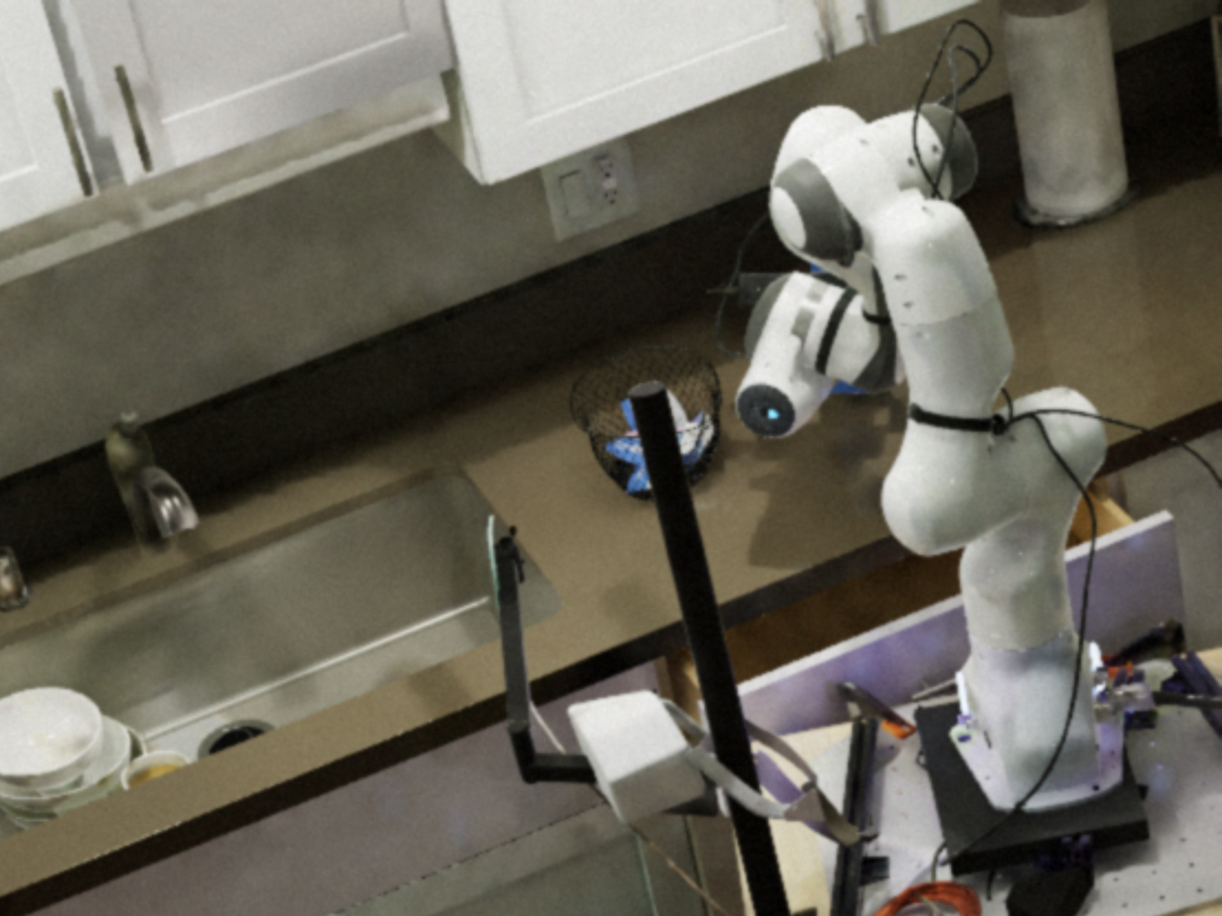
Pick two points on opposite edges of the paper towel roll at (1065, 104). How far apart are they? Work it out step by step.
Real size ≈ 12.8 cm
Endpoints: (1015, 111), (1118, 98)
Size in pixels = √((1118 - 1015)² + (111 - 98)²) = 104 px
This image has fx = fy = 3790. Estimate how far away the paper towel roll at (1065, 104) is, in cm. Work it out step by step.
Depth = focal length · real size / size in pixels = 3790 · 12.8 / 104 = 466.5 cm
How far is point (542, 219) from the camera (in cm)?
472.7
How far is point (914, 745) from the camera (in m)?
4.178
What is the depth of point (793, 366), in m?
4.206
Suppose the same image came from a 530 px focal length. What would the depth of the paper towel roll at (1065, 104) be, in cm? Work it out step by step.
Depth = focal length · real size / size in pixels = 530 · 12.8 / 104 = 65.2 cm
